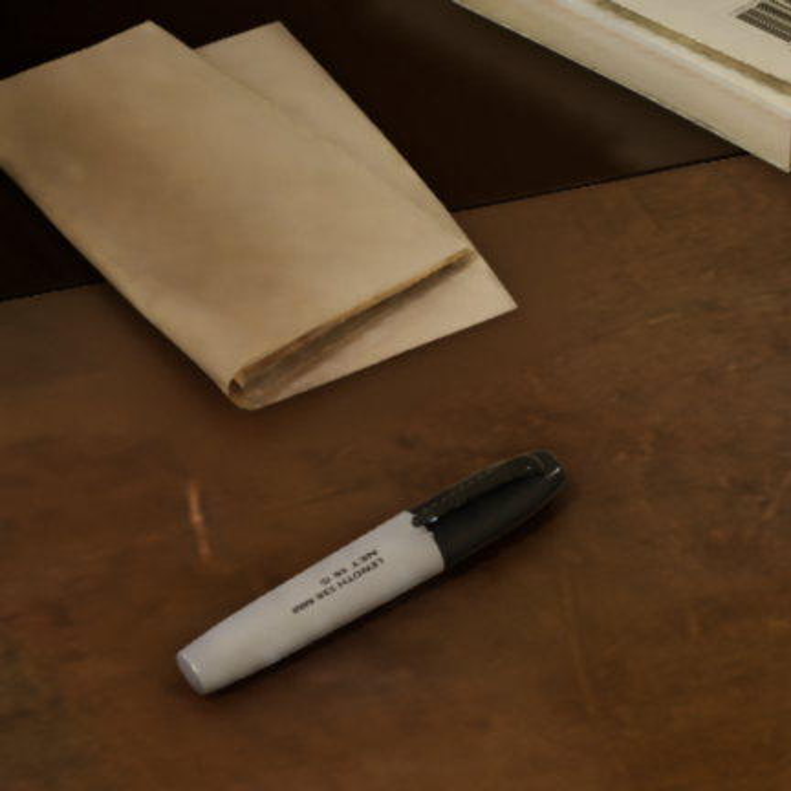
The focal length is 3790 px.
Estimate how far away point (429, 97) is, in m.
1.298
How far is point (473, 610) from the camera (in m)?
1.147
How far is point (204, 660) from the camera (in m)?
1.112
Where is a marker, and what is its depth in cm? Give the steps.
Pixel: (264, 630)
Edge pixels: (187, 680), (431, 536)
Size in pixels = sqrt((431 - 187)^2 + (680 - 536)^2) = 283 px
True size: about 8.7 cm
Distance = focal length * true size / size in pixels = 3790 * 8.7 / 283 = 116.5 cm
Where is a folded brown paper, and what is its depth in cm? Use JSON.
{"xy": [279, 282], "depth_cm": 120.2}
